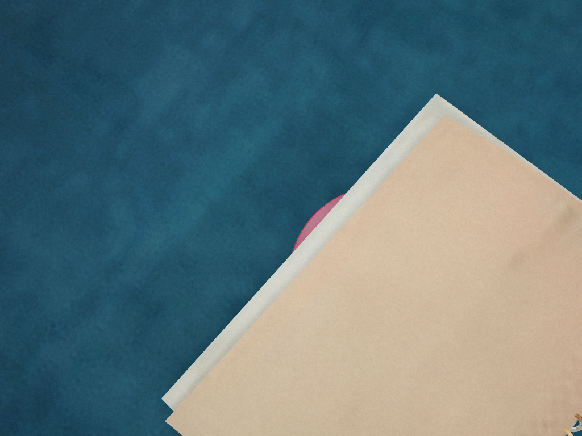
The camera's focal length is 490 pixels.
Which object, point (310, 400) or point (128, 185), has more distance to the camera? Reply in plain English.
In terms of distance to the camera, between point (310, 400) and point (128, 185) the larger belongs to point (128, 185).
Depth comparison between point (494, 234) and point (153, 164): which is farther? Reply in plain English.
Of point (494, 234) and point (153, 164), the one sitting further away is point (153, 164).
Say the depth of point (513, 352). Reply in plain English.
The estimated depth of point (513, 352) from the camera is 22.5 cm.
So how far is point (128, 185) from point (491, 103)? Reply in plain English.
The distance from point (128, 185) to point (491, 103) is 23.7 cm.
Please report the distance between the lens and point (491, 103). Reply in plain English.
In camera coordinates, point (491, 103) has a depth of 31.2 cm.
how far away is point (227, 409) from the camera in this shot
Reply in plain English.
The distance from the camera to point (227, 409) comes out to 22.7 cm.
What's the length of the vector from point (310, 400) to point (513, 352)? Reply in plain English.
Point (513, 352) lies at a distance from point (310, 400) of about 9.5 cm.
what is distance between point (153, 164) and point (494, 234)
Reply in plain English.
The Euclidean distance from point (153, 164) to point (494, 234) measures 20.8 cm.
